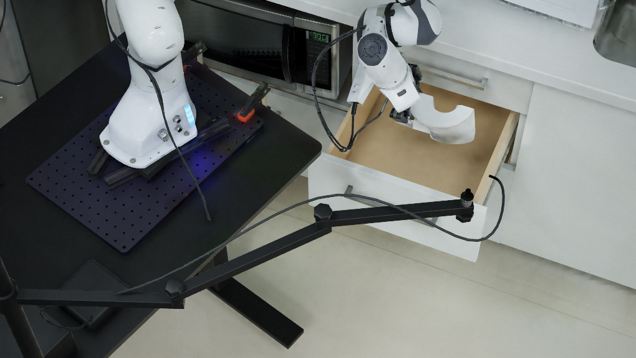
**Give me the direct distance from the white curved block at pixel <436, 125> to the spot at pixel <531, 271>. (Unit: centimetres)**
80 centimeters

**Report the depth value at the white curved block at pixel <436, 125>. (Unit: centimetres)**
274 centimeters

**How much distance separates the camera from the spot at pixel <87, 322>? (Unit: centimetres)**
222 centimeters

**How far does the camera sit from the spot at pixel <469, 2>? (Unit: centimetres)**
280 centimeters

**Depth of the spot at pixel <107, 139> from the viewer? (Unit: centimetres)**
248 centimeters

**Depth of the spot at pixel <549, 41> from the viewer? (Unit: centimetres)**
272 centimeters

